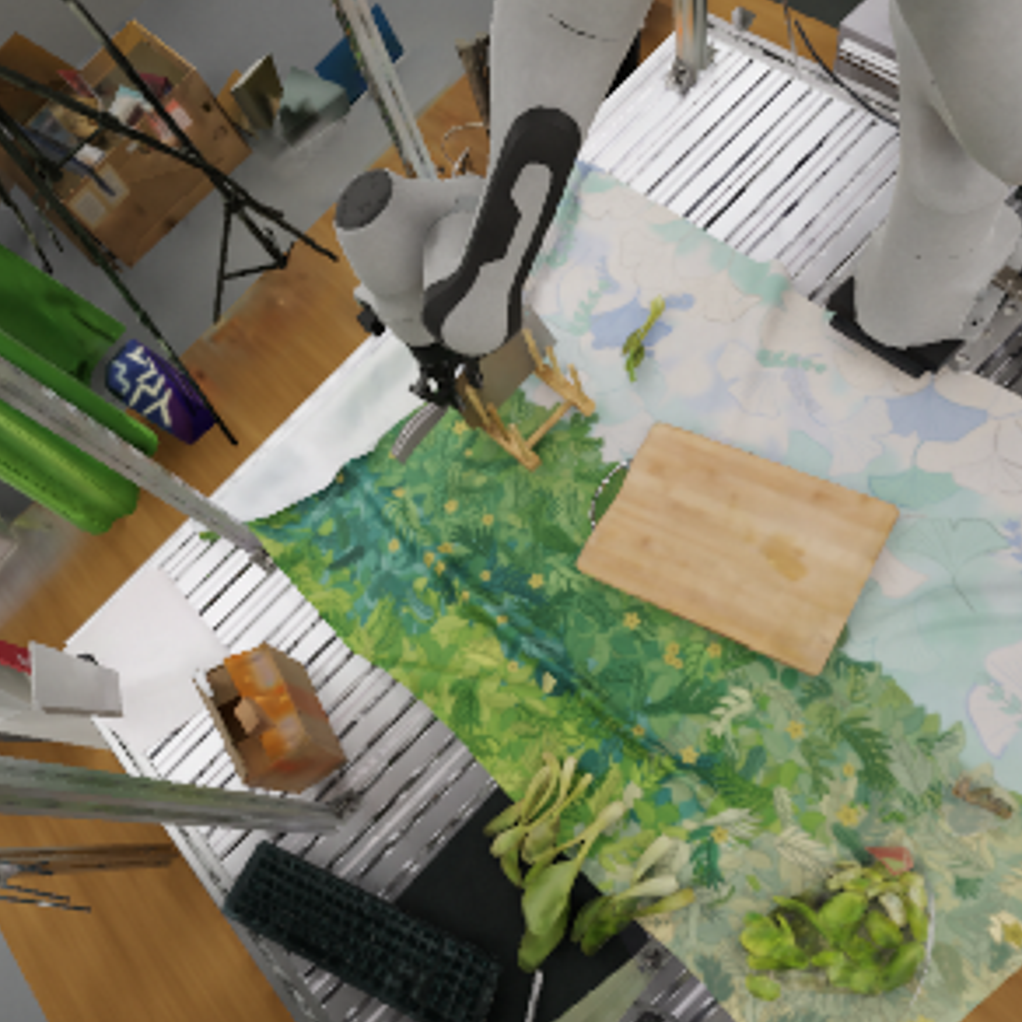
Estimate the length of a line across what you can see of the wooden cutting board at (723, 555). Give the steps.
Real size: about 24.1 cm
Edges: (693, 622), (767, 459)
Apparent size = sqrt((767 - 693)^2 + (622 - 459)^2) = 179 px
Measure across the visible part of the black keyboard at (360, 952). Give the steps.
Real size: about 11.0 cm
Edges: (344, 982), (388, 903)
Apparent size = sqrt((388 - 344)^2 + (982 - 903)^2) = 90 px
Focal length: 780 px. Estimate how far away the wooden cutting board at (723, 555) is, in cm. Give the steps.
Distance = focal length * real size / apparent size = 780 * 24.1 / 179 = 105.0 cm
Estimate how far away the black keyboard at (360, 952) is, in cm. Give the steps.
Distance = focal length * real size / apparent size = 780 * 11.0 / 90 = 95.3 cm
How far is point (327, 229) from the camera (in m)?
2.401
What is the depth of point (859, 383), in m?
1.043
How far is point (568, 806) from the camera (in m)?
0.983
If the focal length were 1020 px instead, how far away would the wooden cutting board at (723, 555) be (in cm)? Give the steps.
Distance = focal length * real size / apparent size = 1020 * 24.1 / 179 = 137.3 cm
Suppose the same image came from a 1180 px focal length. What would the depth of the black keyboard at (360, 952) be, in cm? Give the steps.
Distance = focal length * real size / apparent size = 1180 * 11.0 / 90 = 144.2 cm
